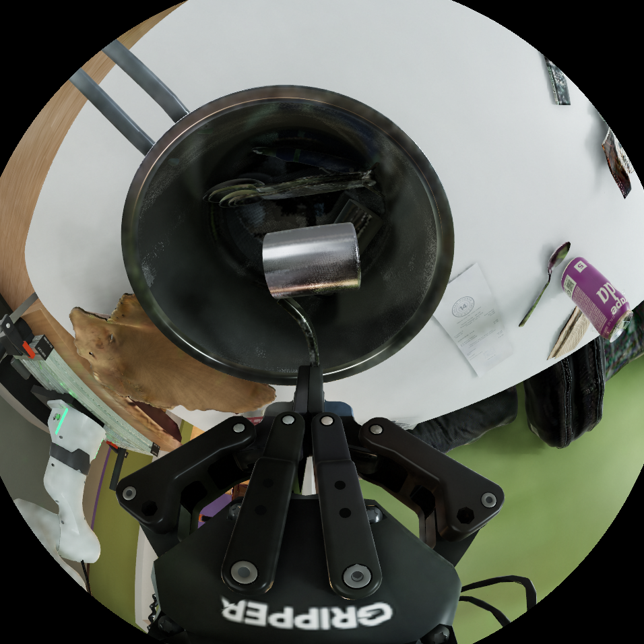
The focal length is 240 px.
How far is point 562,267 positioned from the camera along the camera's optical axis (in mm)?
223

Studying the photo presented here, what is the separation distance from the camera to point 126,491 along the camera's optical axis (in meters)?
0.045

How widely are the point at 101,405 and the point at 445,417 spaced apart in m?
1.080

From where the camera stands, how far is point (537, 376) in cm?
53.4

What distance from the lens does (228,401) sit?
330mm

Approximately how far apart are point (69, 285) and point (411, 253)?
1.397 ft

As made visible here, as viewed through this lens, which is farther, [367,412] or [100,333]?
[367,412]

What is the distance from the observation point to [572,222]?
0.175 meters

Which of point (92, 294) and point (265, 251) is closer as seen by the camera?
point (265, 251)

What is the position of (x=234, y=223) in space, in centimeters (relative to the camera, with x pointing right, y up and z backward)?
(-7.6, 8.6, -19.1)

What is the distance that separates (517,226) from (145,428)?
2.767ft

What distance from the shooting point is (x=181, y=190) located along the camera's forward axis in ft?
0.394

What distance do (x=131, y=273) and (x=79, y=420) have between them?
584 millimetres

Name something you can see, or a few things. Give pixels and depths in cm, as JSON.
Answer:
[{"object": "silver spoon", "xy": [558, 253], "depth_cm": 20.4}, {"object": "short metal cylinder", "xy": [304, 268], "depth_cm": 9.0}, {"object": "white paper", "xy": [469, 292], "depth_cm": 25.2}, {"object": "purple soda can", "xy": [576, 281], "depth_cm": 19.8}]

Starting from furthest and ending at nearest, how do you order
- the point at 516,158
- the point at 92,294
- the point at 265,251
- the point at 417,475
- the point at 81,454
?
the point at 81,454
the point at 92,294
the point at 516,158
the point at 265,251
the point at 417,475

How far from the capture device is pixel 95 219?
163 mm

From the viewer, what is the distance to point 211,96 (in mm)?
116

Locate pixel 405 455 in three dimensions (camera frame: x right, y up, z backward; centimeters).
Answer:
(2.7, -4.4, -6.8)
